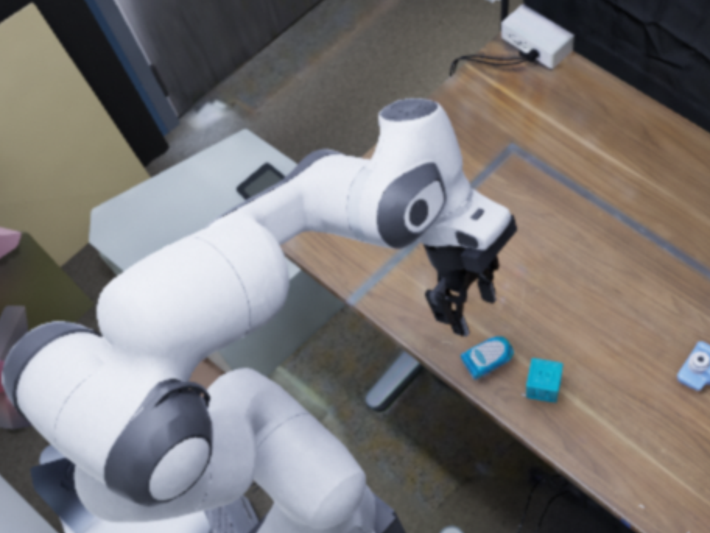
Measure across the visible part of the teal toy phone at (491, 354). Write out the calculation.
True size ≈ 8.8 cm
Edges: (467, 368), (510, 345)
Apparent size = √((510 - 467)² + (368 - 345)²) = 49 px
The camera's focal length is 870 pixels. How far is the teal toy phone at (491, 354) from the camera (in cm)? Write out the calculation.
Depth = focal length × true size / apparent size = 870 × 8.8 / 49 = 156.2 cm
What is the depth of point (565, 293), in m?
1.593
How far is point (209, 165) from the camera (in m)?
2.435
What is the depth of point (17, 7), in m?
2.184
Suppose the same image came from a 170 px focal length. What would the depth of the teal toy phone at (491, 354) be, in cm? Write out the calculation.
Depth = focal length × true size / apparent size = 170 × 8.8 / 49 = 30.5 cm
